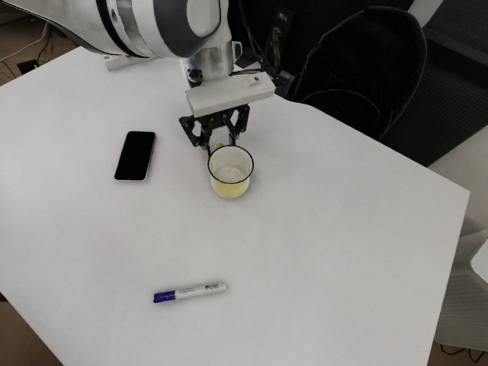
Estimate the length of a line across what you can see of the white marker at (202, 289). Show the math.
Physical size ~ 9.3 cm
Opposite edges: (174, 294), (225, 286)
Size in pixels = sqrt((225 - 174)**2 + (294 - 286)**2) = 52 px
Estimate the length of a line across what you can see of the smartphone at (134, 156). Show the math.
Physical size ~ 7.9 cm
Opposite edges: (120, 153), (151, 160)
Size in pixels = sqrt((151 - 120)**2 + (160 - 153)**2) = 32 px
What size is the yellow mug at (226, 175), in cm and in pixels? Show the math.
Physical size ~ 11.6 cm
Opposite edges: (220, 195), (236, 145)
Size in pixels = sqrt((236 - 220)**2 + (195 - 145)**2) = 52 px
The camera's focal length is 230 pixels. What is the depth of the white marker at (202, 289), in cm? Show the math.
Distance = focal length * physical size / size in pixels = 230 * 9.3 / 52 = 41.1 cm
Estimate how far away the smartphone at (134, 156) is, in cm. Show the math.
Distance = focal length * physical size / size in pixels = 230 * 7.9 / 32 = 56.8 cm
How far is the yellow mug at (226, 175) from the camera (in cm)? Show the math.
Distance = focal length * physical size / size in pixels = 230 * 11.6 / 52 = 51.3 cm
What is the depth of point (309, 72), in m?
0.71
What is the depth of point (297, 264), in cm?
48.0
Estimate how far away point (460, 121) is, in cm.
73.7
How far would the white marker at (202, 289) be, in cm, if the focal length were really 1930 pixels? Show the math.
Distance = focal length * physical size / size in pixels = 1930 * 9.3 / 52 = 345.2 cm
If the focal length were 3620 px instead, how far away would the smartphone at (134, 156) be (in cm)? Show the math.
Distance = focal length * physical size / size in pixels = 3620 * 7.9 / 32 = 893.7 cm
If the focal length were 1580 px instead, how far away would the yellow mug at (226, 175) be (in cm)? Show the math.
Distance = focal length * physical size / size in pixels = 1580 * 11.6 / 52 = 352.5 cm
